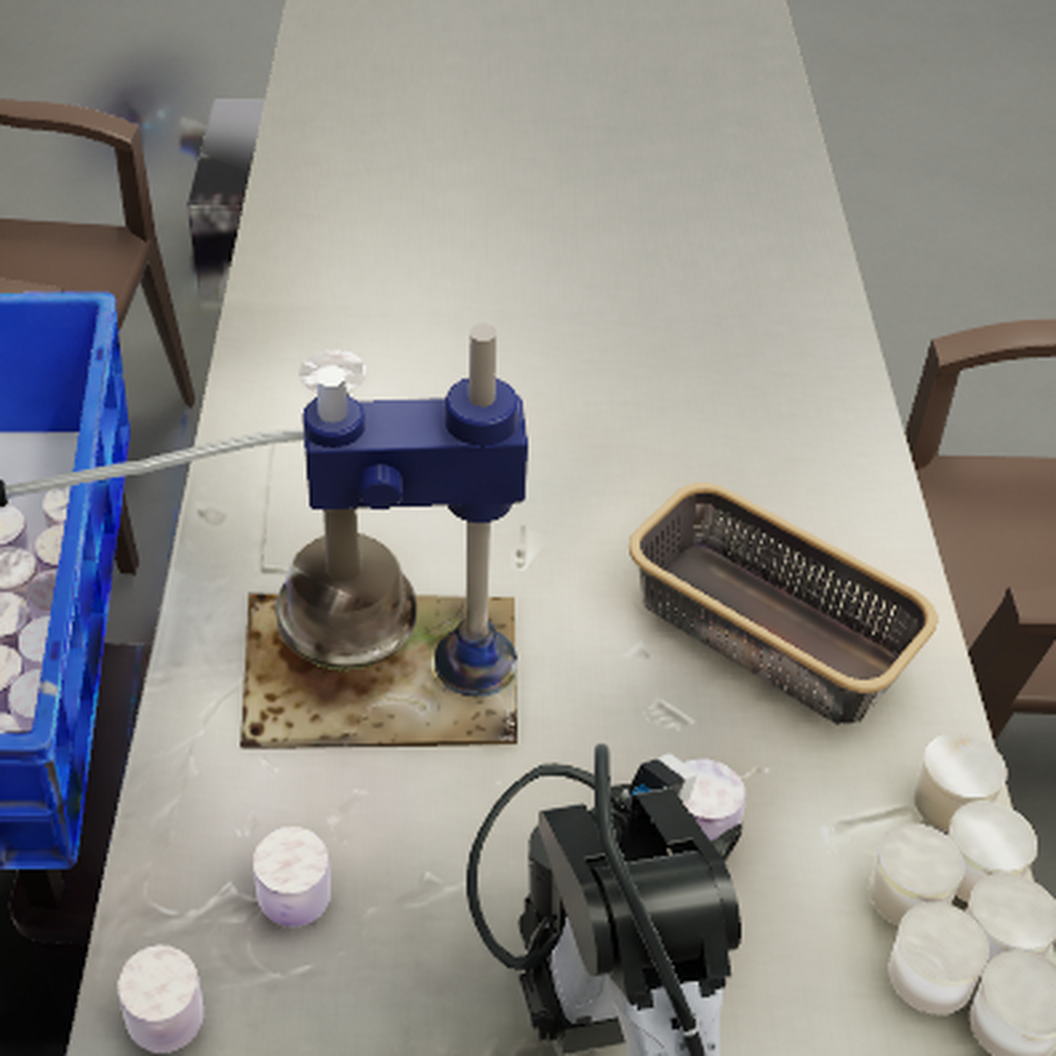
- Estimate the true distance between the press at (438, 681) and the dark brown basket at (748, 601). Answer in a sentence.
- The dark brown basket at (748, 601) lies at a distance from the press at (438, 681) of about 0.33 m.
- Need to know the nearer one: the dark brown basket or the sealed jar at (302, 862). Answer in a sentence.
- Weighing the dark brown basket against the sealed jar at (302, 862) for camera distance, the nearer is the sealed jar.
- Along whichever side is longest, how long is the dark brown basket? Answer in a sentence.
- The estimate for the length of the dark brown basket is 0.27 m.
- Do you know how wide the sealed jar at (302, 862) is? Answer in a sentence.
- A grasp on the sealed jar at (302, 862) requires a jaw opening of about 0.06 m.
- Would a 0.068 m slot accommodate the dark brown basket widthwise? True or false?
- False
